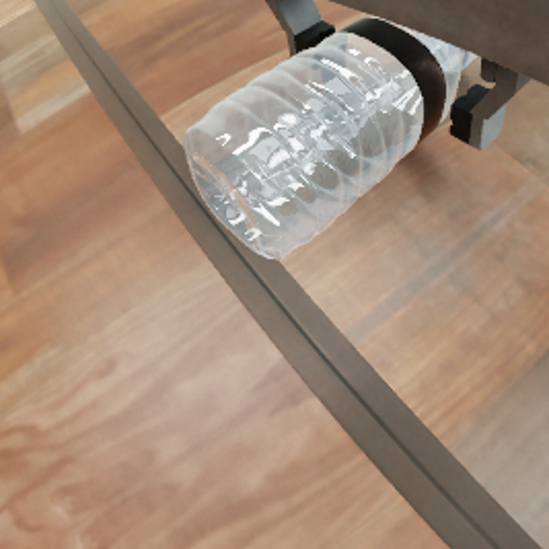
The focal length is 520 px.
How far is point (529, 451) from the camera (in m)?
0.157
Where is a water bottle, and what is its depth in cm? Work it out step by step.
Position in the image: (379, 105)
Opposite edges: (279, 63), (380, 180)
Size in the image = sqrt((380 - 279)^2 + (180 - 63)^2) = 155 px
Real size ≈ 6.0 cm
Depth = focal length * real size / size in the image = 520 * 6.0 / 155 = 20.1 cm
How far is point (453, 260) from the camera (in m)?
0.204
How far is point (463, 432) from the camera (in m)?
0.163
